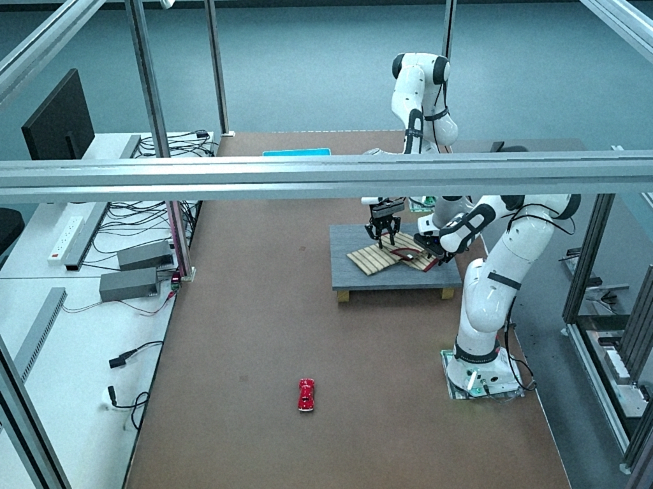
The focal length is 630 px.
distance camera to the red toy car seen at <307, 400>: 1.88m
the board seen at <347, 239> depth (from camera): 2.42m
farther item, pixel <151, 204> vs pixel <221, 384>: Pixel <151, 204>
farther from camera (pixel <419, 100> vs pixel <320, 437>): Pixel <419, 100>
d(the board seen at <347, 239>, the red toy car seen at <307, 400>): 0.74m
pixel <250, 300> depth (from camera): 2.29m
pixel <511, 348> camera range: 2.08m
